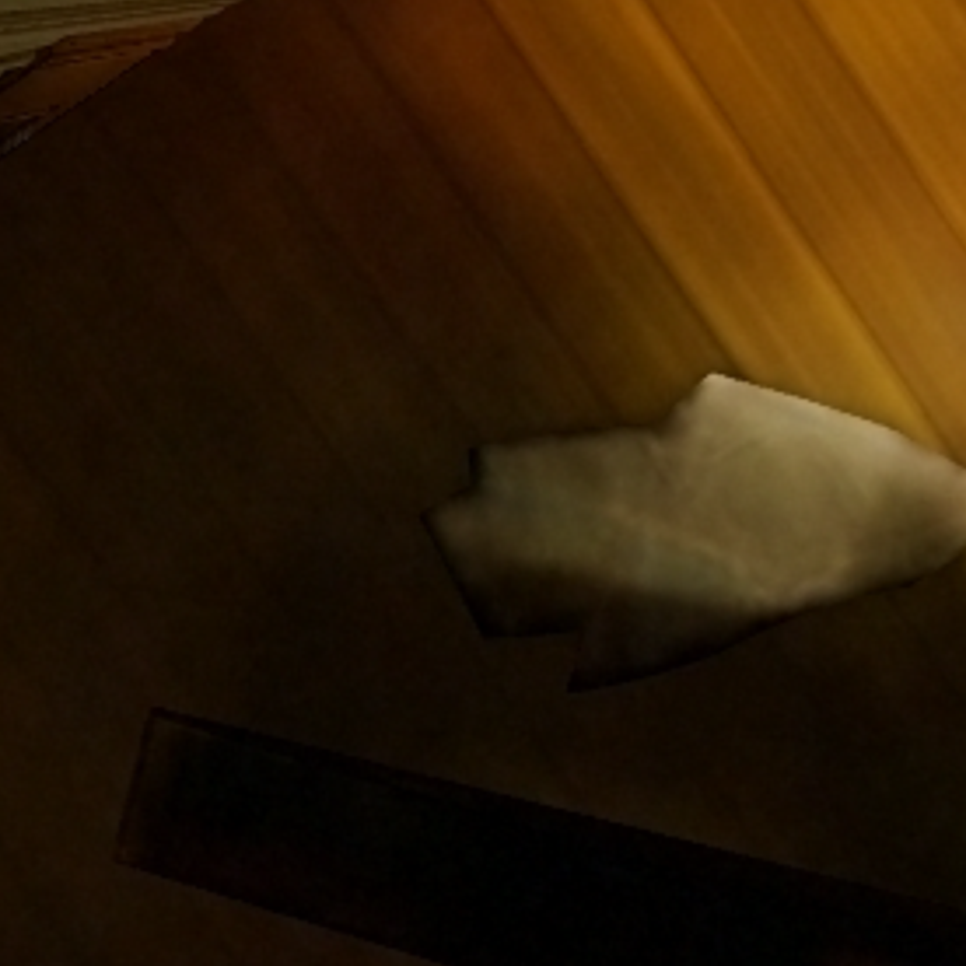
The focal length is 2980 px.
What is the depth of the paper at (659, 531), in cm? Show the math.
Physical size ≈ 22.0 cm
Edges: (458, 593), (930, 450)
Size in the image = √((930 - 458)² + (593 - 450)²) = 493 px
Depth = focal length · physical size / size in the image = 2980 · 22.0 / 493 = 133.0 cm
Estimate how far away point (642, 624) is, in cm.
133.2
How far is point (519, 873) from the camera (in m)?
1.220
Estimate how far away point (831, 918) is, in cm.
121.6
